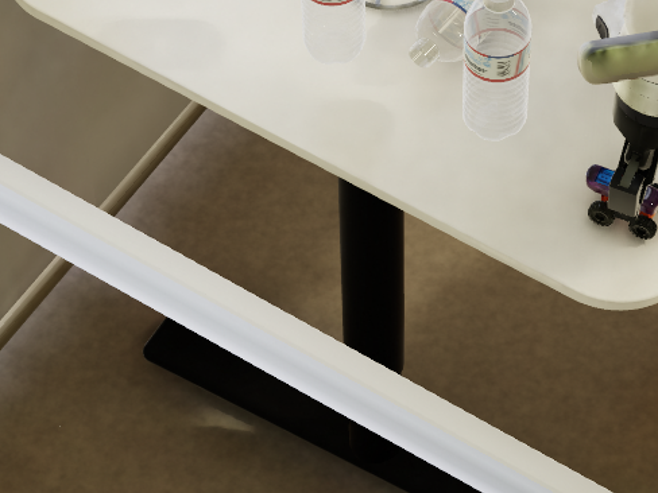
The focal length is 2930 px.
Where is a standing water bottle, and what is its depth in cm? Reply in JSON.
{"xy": [486, 59], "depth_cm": 275.8}
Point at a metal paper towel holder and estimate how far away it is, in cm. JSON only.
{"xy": [413, 4], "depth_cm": 296.5}
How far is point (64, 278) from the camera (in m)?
3.70
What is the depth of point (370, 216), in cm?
308.7
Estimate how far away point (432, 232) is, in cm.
372.7
